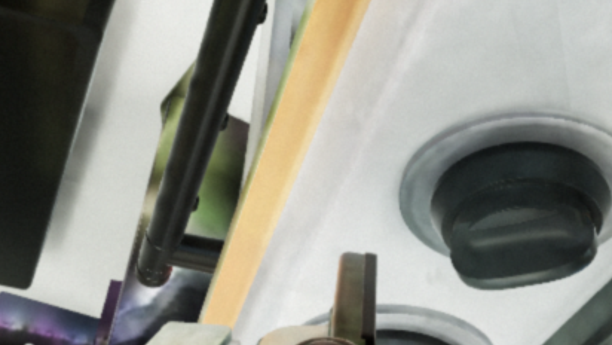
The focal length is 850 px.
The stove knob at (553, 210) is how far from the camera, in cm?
Around 15.9 centimetres.
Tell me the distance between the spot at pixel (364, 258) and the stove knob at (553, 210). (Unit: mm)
Best guess: 37 millimetres.
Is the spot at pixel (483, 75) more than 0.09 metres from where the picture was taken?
Yes
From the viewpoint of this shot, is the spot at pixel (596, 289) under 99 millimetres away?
No
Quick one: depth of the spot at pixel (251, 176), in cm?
Somewhere near 20.8 centimetres.
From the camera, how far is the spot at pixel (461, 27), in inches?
That's 5.7 inches.
